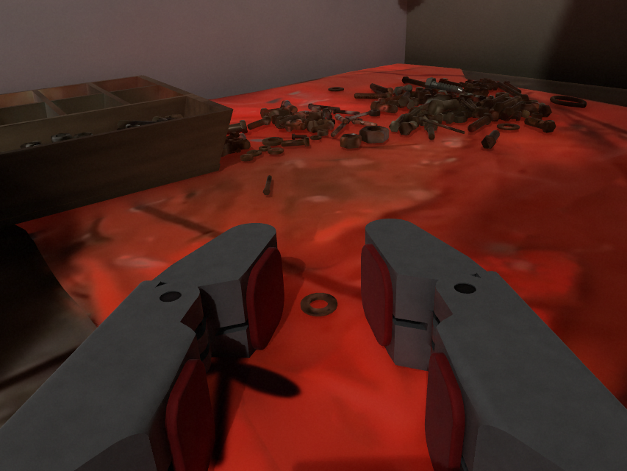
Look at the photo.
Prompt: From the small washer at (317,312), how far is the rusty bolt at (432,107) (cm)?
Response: 30.1 centimetres.

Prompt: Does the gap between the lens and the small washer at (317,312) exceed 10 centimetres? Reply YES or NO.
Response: YES.

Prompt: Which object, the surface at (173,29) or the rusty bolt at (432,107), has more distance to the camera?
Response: The surface at (173,29).

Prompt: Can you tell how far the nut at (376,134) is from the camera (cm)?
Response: 38.3 centimetres.

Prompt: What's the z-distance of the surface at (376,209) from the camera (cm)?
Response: 27.5 centimetres.

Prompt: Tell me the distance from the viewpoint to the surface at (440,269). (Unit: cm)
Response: 14.4 centimetres.

